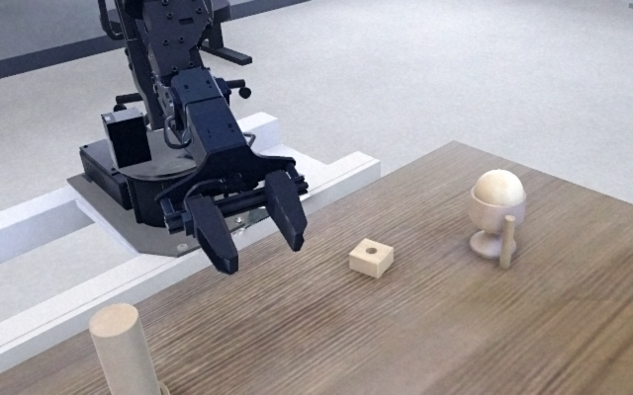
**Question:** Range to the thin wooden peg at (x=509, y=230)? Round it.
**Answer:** It's about 50 cm away.

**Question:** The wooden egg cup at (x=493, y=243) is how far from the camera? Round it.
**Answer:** Estimated at 54 cm.

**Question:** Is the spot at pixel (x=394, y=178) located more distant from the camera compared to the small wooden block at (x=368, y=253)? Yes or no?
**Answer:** yes

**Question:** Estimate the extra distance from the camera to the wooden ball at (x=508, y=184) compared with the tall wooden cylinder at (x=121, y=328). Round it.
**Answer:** It's 15 cm farther away.

